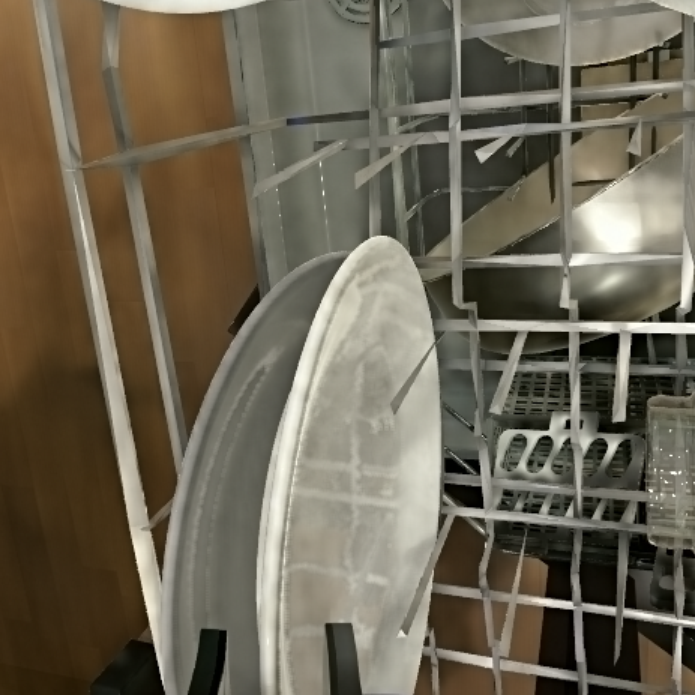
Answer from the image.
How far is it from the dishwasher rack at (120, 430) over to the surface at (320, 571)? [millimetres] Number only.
77

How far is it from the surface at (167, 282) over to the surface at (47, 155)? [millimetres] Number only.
235

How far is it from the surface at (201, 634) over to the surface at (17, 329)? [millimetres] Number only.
1079

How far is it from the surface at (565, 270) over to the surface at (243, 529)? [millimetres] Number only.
151

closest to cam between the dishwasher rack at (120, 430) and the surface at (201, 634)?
surface at (201, 634)

